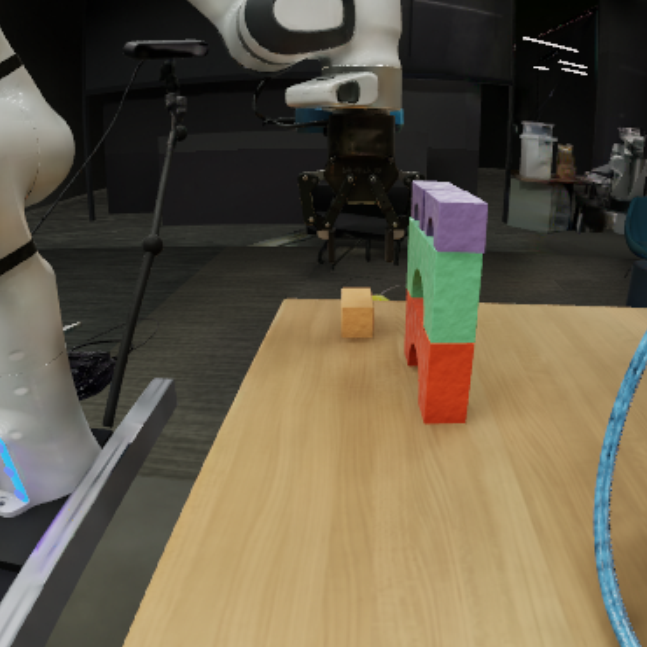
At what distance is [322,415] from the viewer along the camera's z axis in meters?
0.448

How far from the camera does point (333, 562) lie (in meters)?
0.288

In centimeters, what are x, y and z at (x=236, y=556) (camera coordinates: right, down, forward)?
(-5.3, 14.0, 29.2)

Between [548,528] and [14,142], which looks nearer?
[548,528]

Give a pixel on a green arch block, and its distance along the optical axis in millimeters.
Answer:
[445, 310], 394 millimeters

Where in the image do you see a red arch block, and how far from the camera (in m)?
(450, 375), 0.413 m

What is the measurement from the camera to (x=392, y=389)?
0.490 m

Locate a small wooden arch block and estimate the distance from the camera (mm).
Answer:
[354, 312], 594 mm

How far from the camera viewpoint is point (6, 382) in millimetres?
424

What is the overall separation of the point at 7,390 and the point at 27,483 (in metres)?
0.096

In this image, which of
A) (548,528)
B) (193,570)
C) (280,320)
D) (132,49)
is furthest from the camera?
(132,49)

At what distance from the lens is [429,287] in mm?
408

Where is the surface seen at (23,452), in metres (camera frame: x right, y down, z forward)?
(-0.291, 0.124, 0.441)

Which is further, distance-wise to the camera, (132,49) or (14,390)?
(132,49)

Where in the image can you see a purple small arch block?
[464,231]

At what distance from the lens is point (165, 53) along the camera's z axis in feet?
2.625

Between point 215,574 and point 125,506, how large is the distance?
1.674 meters

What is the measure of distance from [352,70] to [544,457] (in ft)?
1.336

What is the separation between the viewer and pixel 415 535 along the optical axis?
30.6cm

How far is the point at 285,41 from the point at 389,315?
0.365 metres

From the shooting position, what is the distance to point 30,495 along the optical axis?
450 mm
